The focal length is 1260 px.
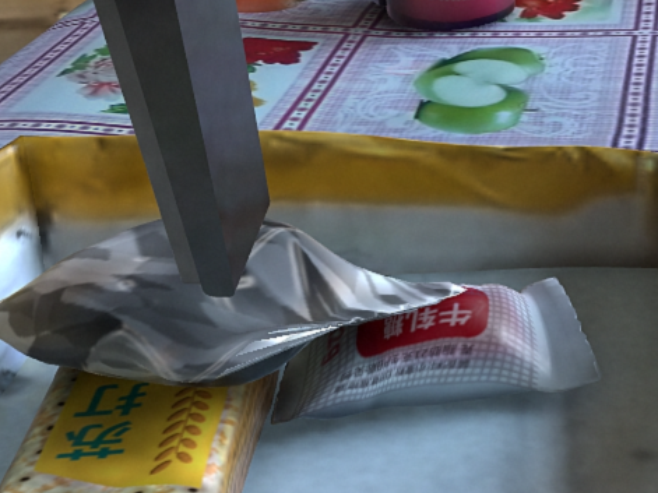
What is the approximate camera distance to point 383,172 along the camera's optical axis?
1.161 ft

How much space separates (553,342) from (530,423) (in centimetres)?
2.4

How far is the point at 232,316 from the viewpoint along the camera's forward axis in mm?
271

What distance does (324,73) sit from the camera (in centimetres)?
51.7

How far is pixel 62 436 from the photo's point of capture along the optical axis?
0.909 ft

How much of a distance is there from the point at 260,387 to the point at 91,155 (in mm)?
98

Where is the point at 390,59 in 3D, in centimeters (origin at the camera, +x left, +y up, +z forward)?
(-2.6, 7.9, 52.7)

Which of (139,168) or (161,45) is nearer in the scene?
(161,45)

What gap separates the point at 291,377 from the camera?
30.9 centimetres

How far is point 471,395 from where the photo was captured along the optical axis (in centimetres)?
29.7

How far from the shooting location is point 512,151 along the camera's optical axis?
34.5 cm

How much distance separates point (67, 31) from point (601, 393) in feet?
1.204

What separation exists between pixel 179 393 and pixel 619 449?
0.099 metres

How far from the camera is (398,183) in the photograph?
35.4cm

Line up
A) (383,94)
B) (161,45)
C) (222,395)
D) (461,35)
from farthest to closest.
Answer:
(461,35) > (383,94) > (222,395) > (161,45)

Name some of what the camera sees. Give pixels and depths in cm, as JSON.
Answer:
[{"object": "silver foil pack", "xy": [183, 328], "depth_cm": 26.7}]

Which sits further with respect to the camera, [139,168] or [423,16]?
[423,16]

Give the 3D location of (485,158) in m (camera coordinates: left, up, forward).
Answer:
(-0.043, 0.024, 0.347)
